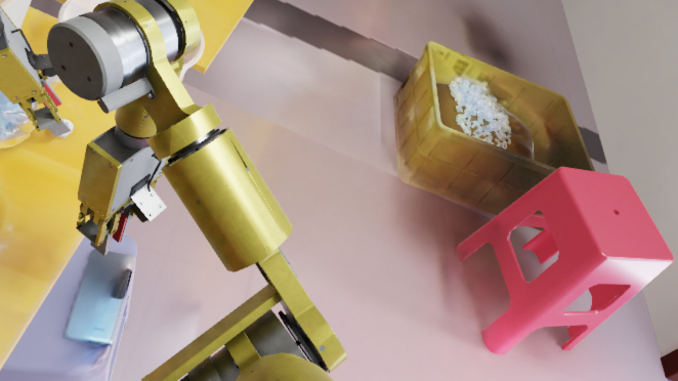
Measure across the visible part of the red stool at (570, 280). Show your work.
Actual size ~ 41.4 cm
Edges: (511, 203), (602, 322)
Size in the image = sqrt((602 - 511)**2 + (322 - 203)**2) = 150 px
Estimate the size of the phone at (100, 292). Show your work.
Actual size ~ 15.3 cm
Edges: (88, 343), (111, 252)
Size in the image = sqrt((111 - 88)**2 + (343 - 252)**2) = 94 px
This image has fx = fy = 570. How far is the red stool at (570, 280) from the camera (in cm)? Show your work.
Depth = focal length * actual size / size in the image = 570 * 41.4 / 150 = 157.3 cm
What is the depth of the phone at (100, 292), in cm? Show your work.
Depth = focal length * actual size / size in the image = 570 * 15.3 / 94 = 92.8 cm
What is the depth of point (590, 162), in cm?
196.8
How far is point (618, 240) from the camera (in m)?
1.425
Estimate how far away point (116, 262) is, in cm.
97.3
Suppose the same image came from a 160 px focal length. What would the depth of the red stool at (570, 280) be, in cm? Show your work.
Depth = focal length * actual size / size in the image = 160 * 41.4 / 150 = 44.2 cm
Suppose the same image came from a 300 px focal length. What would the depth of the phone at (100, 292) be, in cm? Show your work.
Depth = focal length * actual size / size in the image = 300 * 15.3 / 94 = 48.8 cm
